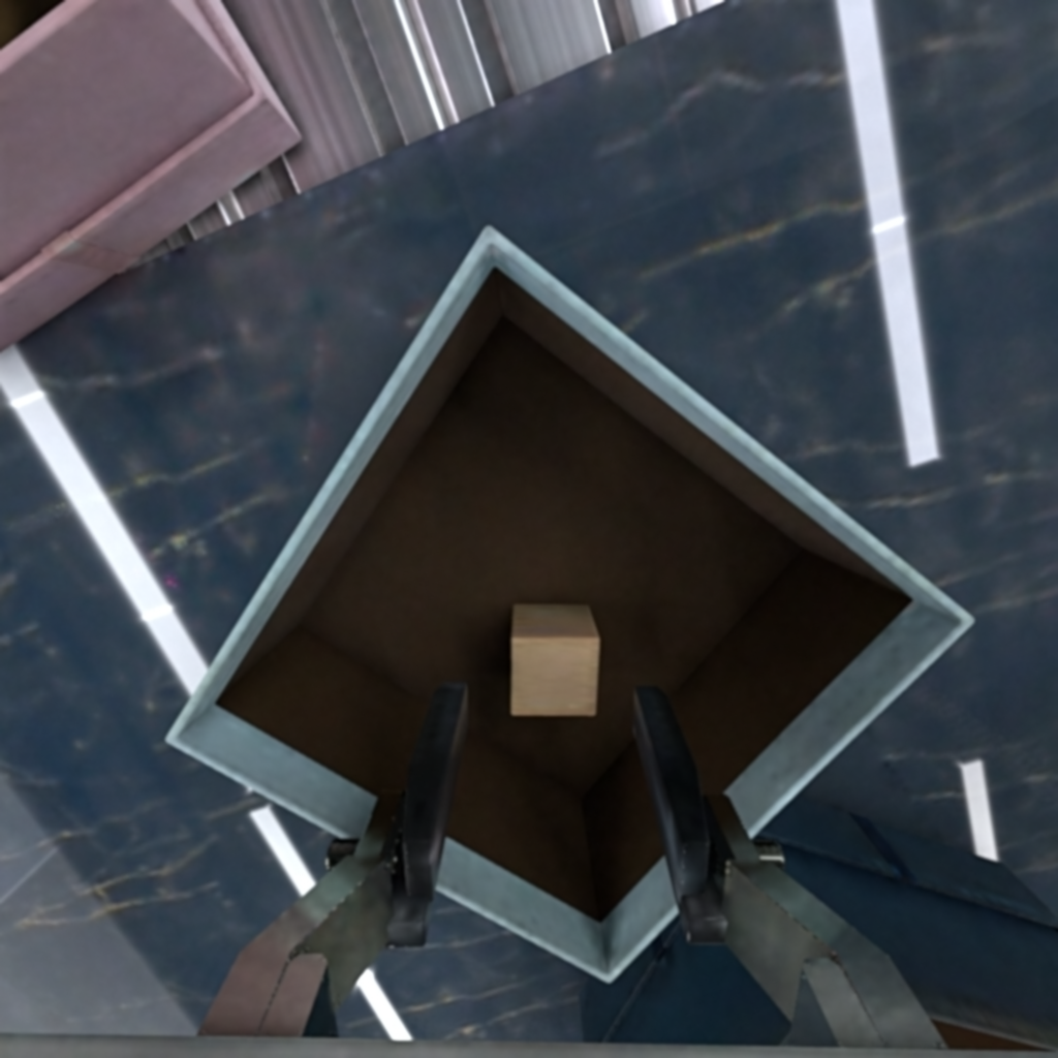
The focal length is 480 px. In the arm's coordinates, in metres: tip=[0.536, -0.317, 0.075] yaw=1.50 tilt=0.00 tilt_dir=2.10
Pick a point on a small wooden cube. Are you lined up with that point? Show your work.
Small wooden cube: at (547, 656)
Spot straight below the gripper: (551, 676)
Error right in the picture ≈ -0.001 m
Error up in the picture ≈ 0.007 m
Picture right, in the arm's axes = (cos(yaw), sin(yaw)) = (cos(1.50), sin(1.50)) = (0.071, 0.997)
Picture up, in the arm's axes = (-sin(yaw), cos(yaw)) = (-0.997, 0.071)
Move = error right * picture right + error up * picture up = -0.001 * (0.071, 0.997) + 0.007 * (-0.997, 0.071) = (-0.007, -0.001) m
New position = tip + move = (0.536, -0.317) + (-0.007, -0.001) = (0.529, -0.318) m
Distance to move = sqrt((-0.007)^2 + (-0.001)^2) = 0.007 m
Lined up (within 0.02 m)? 0.007 < 0.02, so yes
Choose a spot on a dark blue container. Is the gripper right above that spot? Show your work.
Dark blue container: at (890, 856)
Spot straight below the gripper: (551, 676)
Error right in the picture ≈ 0.140 m
Error up in the picture ≈ -0.089 m
Picture right, in the arm's axes = (cos(yaw), sin(yaw)) = (cos(1.50), sin(1.50)) = (0.071, 0.997)
Picture up, in the arm's axes = (-sin(yaw), cos(yaw)) = (-0.997, 0.071)
Move = error right * picture right + error up * picture up = 0.140 * (0.071, 0.997) + (-0.089) * (-0.997, 0.071) = (0.099, 0.133) m
New position = tip + move = (0.536, -0.317) + (0.099, 0.133) = (0.635, -0.184) m
Distance to move = sqrt(0.099^2 + 0.133^2) = 0.166 m
Lined up (within 0.02 m)? 0.166 >= 0.02, so no
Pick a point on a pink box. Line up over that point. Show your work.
Pink box: at (164, 197)
Spot straight below the gripper: (551, 676)
Error right in the picture ≈ -0.116 m
Error up in the picture ≈ 0.148 m
Picture right, in the arm's axes = (cos(yaw), sin(yaw)) = (cos(1.50), sin(1.50)) = (0.071, 0.997)
Picture up, in the arm's axes = (-sin(yaw), cos(yaw)) = (-0.997, 0.071)
Move = error right * picture right + error up * picture up = -0.116 * (0.071, 0.997) + 0.148 * (-0.997, 0.071) = (-0.156, -0.105) m
New position = tip + move = (0.536, -0.317) + (-0.156, -0.105) = (0.380, -0.422) m
Distance to move = sqrt((-0.156)^2 + (-0.105)^2) = 0.188 m
Lined up before the move (within 0.02 m)? 0.188 >= 0.02, so no
